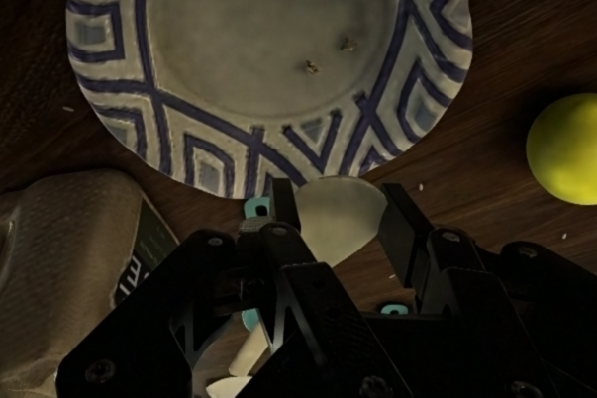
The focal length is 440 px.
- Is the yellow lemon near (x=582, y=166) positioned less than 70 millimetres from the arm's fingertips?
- no
